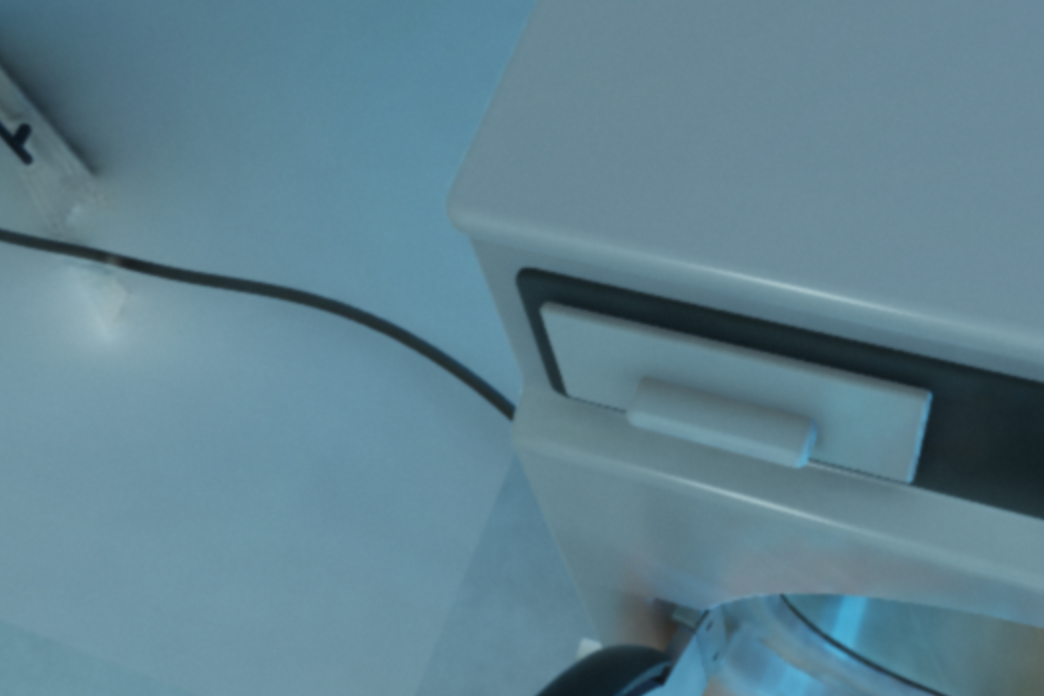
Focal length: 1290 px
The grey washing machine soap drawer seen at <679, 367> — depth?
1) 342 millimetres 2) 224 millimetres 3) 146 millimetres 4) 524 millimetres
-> 1) 342 millimetres
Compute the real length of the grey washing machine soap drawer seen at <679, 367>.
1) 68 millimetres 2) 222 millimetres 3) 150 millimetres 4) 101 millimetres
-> 4) 101 millimetres
